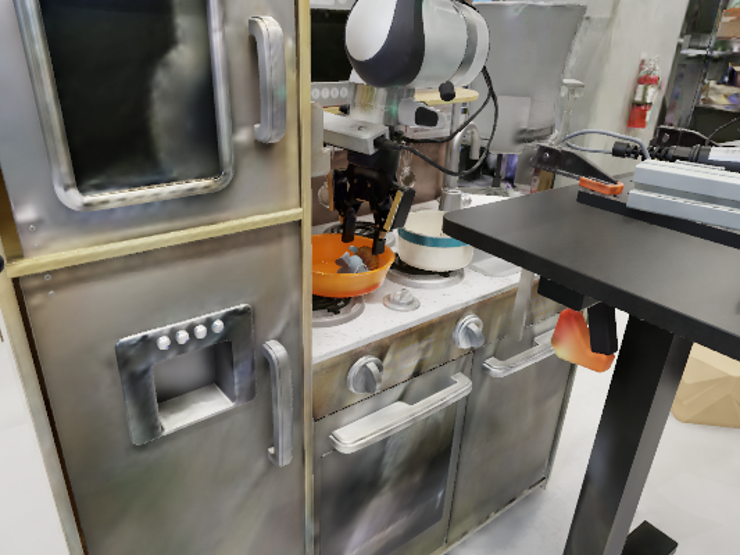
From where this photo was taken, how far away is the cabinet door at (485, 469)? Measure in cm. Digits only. 102.7
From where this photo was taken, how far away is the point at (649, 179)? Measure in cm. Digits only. 49.7
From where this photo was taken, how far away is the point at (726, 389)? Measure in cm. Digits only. 136.7
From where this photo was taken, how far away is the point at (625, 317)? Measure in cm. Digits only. 197.9
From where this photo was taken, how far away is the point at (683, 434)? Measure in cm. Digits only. 140.9
